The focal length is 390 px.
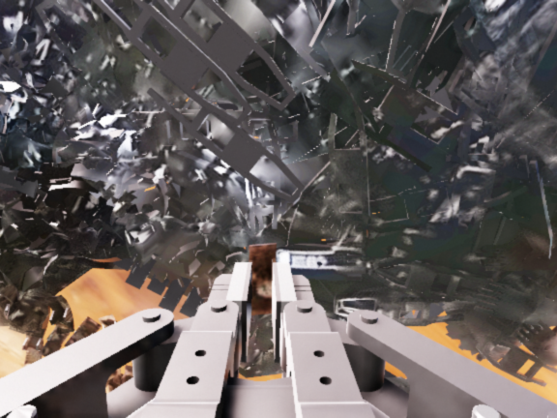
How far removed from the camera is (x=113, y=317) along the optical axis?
290mm

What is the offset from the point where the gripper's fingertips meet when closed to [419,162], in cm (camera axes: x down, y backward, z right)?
(-6.0, -6.6, 8.6)

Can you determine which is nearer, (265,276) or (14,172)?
(265,276)

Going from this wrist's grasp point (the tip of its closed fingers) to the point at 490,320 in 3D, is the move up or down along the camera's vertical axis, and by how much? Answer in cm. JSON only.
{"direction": "down", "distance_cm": 4.9}

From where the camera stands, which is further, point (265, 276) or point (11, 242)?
point (11, 242)

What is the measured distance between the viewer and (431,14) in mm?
193

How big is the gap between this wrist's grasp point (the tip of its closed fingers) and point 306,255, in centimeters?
10.1

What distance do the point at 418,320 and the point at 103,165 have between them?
0.758ft

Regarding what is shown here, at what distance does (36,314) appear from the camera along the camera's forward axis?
289 mm

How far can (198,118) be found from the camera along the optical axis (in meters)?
0.224

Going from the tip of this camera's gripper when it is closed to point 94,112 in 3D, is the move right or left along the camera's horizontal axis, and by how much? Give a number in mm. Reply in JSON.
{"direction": "left", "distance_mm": 103}

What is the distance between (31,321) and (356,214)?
25.1 centimetres

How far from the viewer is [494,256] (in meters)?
0.252

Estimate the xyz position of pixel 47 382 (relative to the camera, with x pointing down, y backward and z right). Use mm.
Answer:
(36, -81, -48)

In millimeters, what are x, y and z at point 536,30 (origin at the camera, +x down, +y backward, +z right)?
(-91, -199, 132)

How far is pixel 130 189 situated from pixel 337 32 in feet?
0.516

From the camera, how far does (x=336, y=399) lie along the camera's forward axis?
71 mm

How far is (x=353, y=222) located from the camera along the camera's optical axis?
9.58 inches

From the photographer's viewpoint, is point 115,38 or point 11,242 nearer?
point 115,38

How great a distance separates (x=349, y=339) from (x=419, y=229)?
141 millimetres

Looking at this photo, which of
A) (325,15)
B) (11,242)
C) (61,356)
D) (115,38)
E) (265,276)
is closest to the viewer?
(61,356)

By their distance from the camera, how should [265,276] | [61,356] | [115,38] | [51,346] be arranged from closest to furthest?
1. [61,356]
2. [265,276]
3. [115,38]
4. [51,346]

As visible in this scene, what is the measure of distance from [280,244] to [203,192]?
6.2 cm

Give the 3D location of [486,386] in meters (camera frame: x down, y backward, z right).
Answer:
(0.038, -0.084, 0.045)

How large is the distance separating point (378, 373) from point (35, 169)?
9.31 inches

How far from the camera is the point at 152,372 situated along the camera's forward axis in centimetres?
10.5

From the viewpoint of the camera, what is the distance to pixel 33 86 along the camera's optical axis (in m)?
0.224
